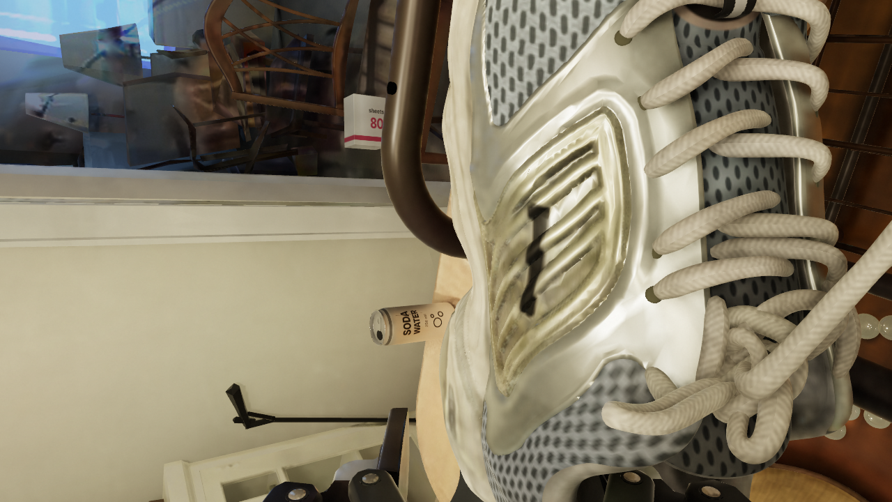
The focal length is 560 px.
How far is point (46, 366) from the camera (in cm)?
154.6
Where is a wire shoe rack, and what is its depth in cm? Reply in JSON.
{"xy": [420, 56], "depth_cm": 20.2}
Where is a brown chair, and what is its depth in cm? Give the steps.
Location: (215, 12)
Edge pixels: (205, 40), (347, 58)
Apparent size = √((347 - 205)² + (58 - 40)²) = 143 px
Actual size ≈ 44.7 cm
Depth = focal length × actual size / apparent size = 560 × 44.7 / 143 = 175.0 cm
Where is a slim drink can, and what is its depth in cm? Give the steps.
Location: (400, 328)
Edge pixels: (411, 305), (414, 342)
Apparent size = √((414 - 411)² + (342 - 305)²) = 37 px
Actual size ≈ 5.7 cm
Depth = focal length × actual size / apparent size = 560 × 5.7 / 37 = 86.3 cm
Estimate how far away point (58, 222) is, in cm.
135.3
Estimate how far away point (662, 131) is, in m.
0.131
